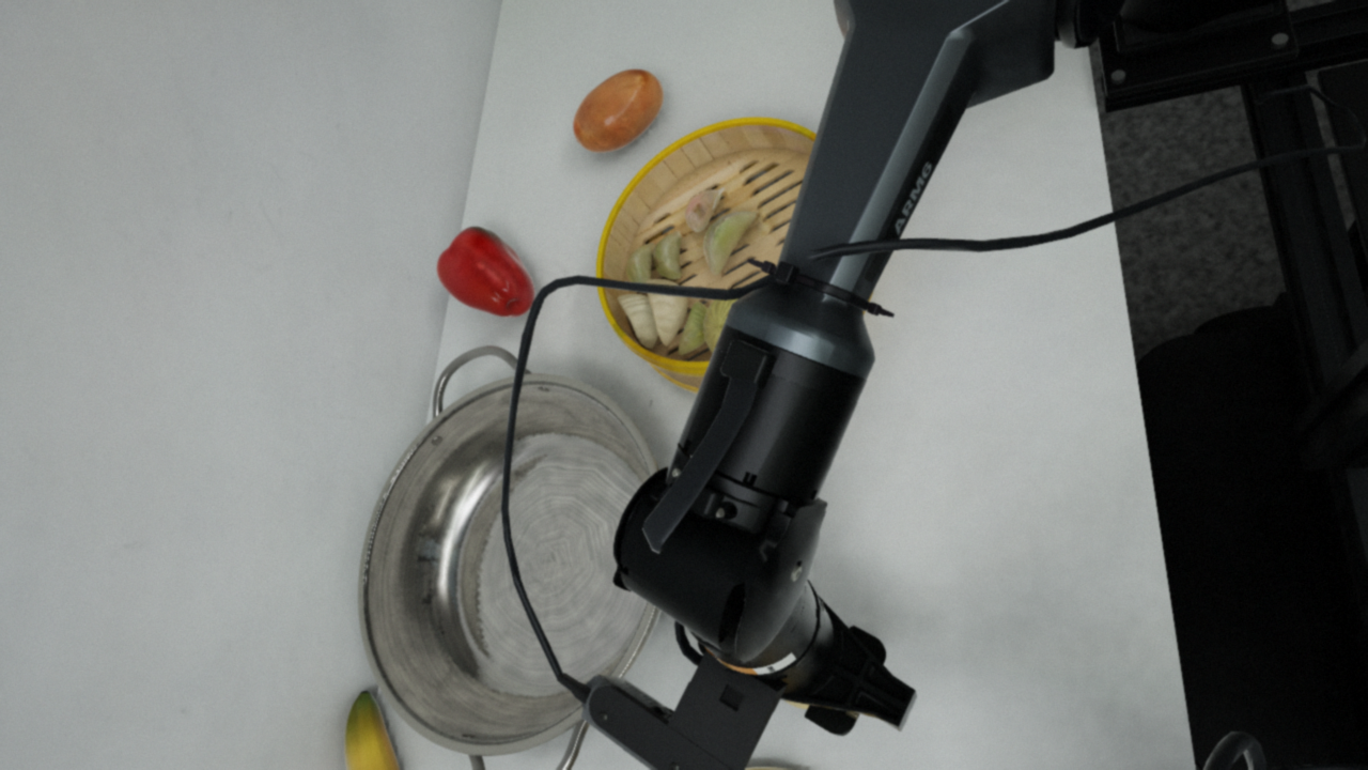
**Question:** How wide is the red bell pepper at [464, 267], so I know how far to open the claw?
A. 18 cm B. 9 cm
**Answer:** B. 9 cm

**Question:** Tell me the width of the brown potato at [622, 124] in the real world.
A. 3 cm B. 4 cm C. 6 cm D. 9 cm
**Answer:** C. 6 cm

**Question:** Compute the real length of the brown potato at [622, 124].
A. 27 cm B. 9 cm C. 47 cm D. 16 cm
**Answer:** B. 9 cm

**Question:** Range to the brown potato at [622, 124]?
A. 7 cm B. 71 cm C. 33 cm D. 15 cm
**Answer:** B. 71 cm

